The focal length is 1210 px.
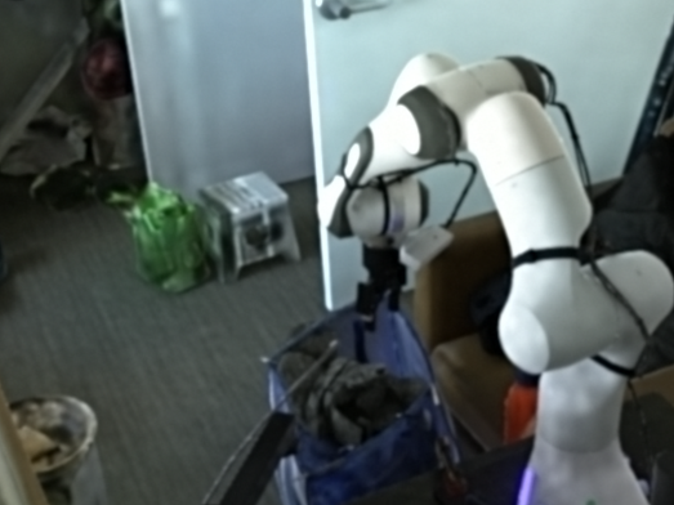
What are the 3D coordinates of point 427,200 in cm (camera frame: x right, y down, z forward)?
(14.9, -8.6, 200.6)

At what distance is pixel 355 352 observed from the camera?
248.7 centimetres

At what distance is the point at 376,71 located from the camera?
3204 mm

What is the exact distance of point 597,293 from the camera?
1506 mm

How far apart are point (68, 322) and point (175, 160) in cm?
72.5

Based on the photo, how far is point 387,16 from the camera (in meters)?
3.139

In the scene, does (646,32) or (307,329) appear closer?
(307,329)

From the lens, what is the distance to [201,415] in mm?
3162

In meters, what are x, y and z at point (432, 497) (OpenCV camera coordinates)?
(0.144, 0.370, 1.817)

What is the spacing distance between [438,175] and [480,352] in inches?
37.32

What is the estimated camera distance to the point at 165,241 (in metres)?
3.579

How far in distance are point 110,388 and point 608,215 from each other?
1468 mm

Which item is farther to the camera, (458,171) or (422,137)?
(458,171)

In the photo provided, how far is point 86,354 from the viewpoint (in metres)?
3.424

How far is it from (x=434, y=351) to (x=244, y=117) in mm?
1633

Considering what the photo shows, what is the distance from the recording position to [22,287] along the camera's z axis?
3.745 m

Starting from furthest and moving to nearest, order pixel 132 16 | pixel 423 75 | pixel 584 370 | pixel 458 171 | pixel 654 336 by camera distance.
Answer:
pixel 132 16 > pixel 458 171 > pixel 654 336 > pixel 423 75 > pixel 584 370
